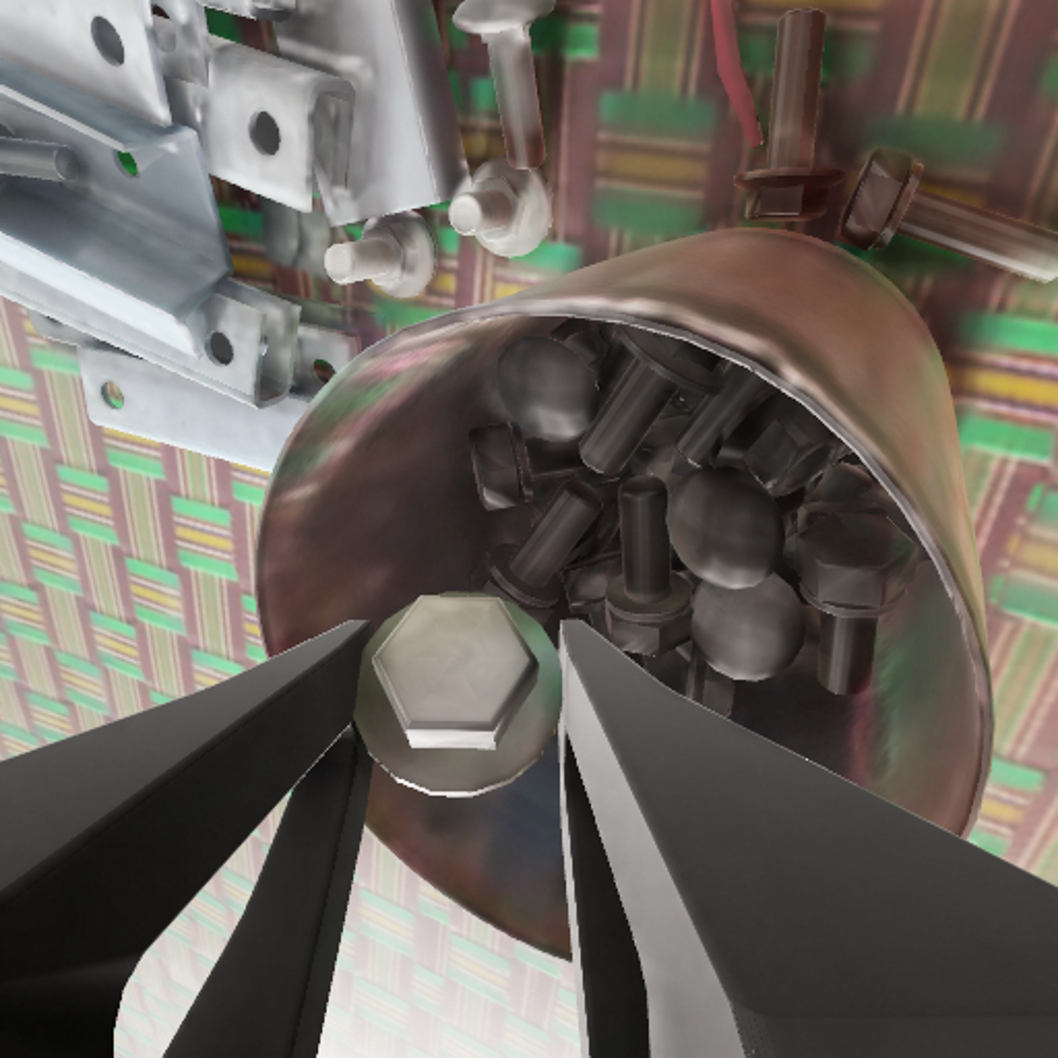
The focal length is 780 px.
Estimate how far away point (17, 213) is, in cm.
23.8
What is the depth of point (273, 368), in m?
0.25
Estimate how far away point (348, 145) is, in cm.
21.1
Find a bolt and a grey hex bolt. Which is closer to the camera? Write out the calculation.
Bolt: pixel (747, 635), depth ≈ 16.1 cm
Grey hex bolt: pixel (428, 713), depth ≈ 8.1 cm
Comparison: 8.1 < 16.1
Closer: grey hex bolt
